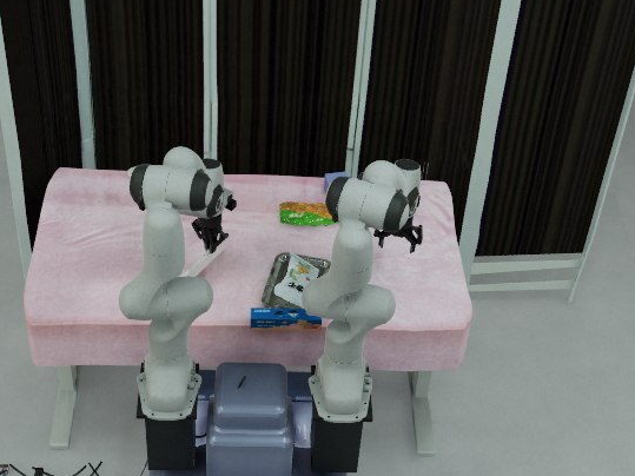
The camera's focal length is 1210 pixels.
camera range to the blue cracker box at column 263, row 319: 366cm
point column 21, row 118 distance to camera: 406cm
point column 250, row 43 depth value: 425cm
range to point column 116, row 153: 459cm
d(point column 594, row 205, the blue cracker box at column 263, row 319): 155cm
